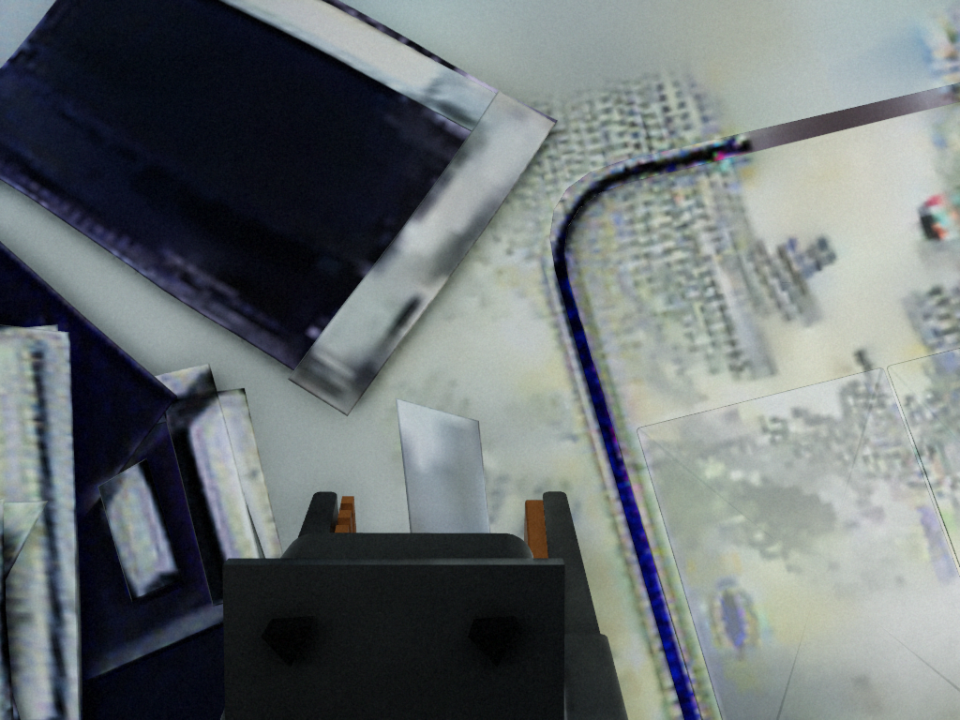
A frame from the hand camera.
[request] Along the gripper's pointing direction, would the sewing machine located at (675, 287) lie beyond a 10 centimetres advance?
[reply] no
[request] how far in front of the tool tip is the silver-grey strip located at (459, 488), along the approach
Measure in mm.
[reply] 17 millimetres
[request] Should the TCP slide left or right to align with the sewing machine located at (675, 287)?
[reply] right
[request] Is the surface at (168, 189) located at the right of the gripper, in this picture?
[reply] no
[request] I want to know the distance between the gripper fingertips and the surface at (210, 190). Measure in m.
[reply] 0.09 metres
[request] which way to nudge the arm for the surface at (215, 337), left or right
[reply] left
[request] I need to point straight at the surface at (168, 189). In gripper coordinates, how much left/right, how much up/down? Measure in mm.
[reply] left 57 millimetres / up 42 millimetres
